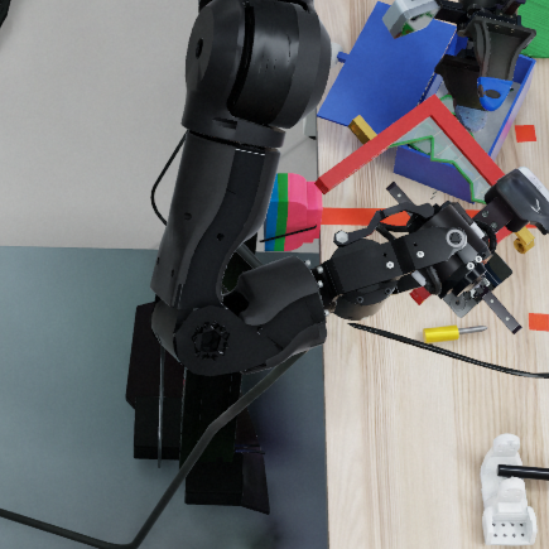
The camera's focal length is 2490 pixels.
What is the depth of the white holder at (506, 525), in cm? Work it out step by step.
Real span ≈ 10.1 cm
Edge pixels: (504, 434), (510, 544)
Span in pixels = √((510 − 504)² + (544 − 434)²) = 110 px
Depth = focal length × real span / span in pixels = 2490 × 10.1 / 110 = 228.6 cm
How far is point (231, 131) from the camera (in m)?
1.924
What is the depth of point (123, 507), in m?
2.806
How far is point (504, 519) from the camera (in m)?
2.254
